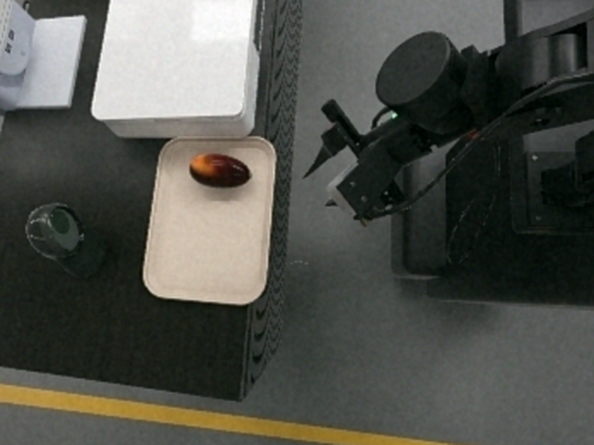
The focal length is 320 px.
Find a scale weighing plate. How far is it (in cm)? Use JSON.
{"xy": [183, 0], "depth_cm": 62.7}
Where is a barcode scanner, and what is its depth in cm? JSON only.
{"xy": [60, 222], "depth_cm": 57.7}
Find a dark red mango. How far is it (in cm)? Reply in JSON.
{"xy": [226, 166], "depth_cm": 59.5}
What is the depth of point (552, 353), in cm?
127.8
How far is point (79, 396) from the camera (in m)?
1.583
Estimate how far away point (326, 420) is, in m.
1.376
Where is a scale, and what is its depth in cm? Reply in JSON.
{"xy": [195, 130], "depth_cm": 62.9}
